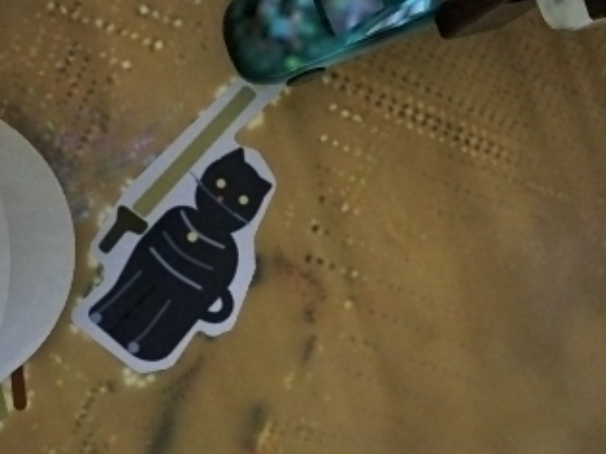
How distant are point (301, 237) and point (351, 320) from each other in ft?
0.097

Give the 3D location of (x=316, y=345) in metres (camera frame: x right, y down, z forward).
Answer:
(0.004, 0.036, 0.187)

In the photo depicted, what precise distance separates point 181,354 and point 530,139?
126mm

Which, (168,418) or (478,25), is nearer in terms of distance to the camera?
(478,25)

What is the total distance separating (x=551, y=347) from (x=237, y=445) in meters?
0.102

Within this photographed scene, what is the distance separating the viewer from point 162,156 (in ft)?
0.598

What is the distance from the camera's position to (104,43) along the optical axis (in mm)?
180

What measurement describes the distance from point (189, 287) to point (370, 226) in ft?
0.188

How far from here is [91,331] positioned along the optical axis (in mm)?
183

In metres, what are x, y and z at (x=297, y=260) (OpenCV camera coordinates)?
(-0.002, 0.010, 0.185)

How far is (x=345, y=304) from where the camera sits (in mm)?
187

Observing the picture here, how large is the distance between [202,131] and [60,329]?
0.071 m

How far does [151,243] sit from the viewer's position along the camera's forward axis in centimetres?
18.3

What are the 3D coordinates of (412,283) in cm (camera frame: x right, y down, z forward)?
(3.4, 1.8, 18.8)

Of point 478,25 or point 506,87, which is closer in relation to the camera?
point 478,25

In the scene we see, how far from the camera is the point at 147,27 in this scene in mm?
181

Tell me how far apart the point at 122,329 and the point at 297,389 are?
0.180ft

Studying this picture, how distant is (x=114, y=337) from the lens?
0.602 ft

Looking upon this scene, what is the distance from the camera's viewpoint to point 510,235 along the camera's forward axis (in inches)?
7.42

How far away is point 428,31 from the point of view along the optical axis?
0.185 meters

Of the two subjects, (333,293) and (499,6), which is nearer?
(499,6)
